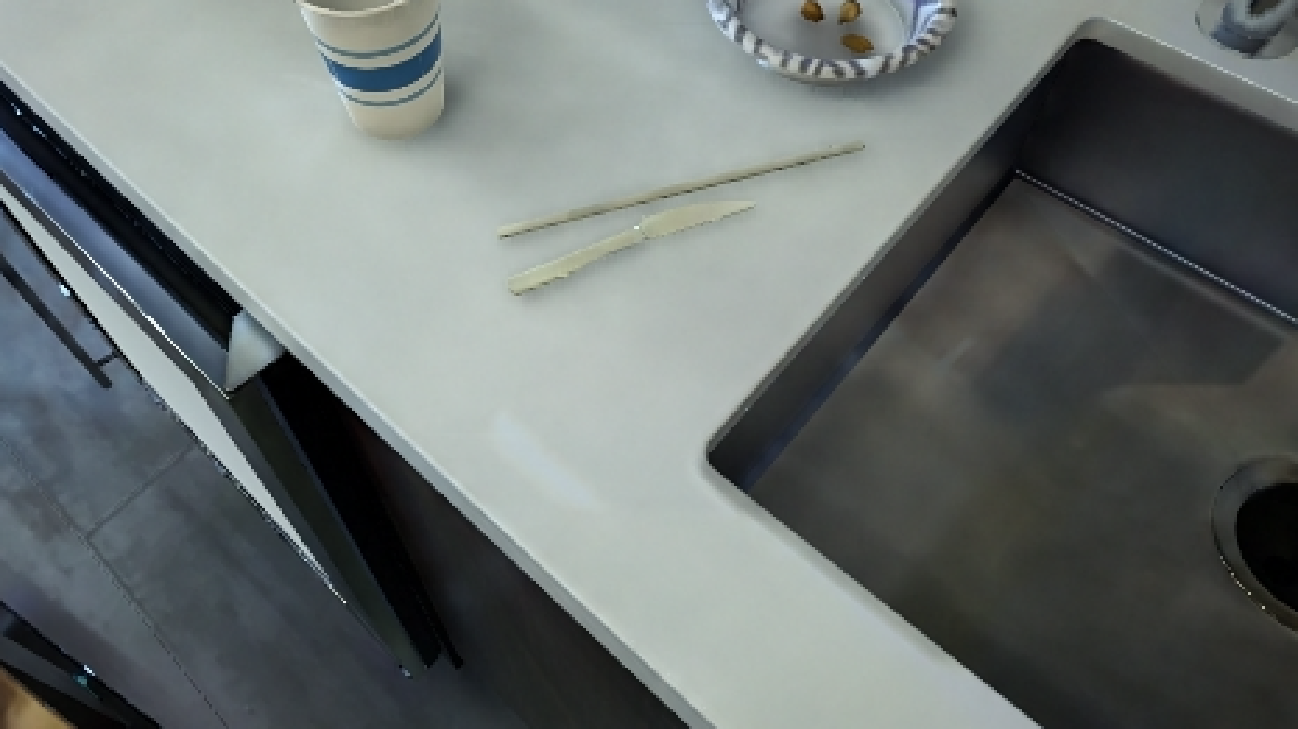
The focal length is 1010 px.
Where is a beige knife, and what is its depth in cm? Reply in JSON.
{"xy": [635, 236], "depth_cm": 56.0}
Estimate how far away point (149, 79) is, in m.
0.665
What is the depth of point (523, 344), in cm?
53.0
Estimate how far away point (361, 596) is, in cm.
89.4
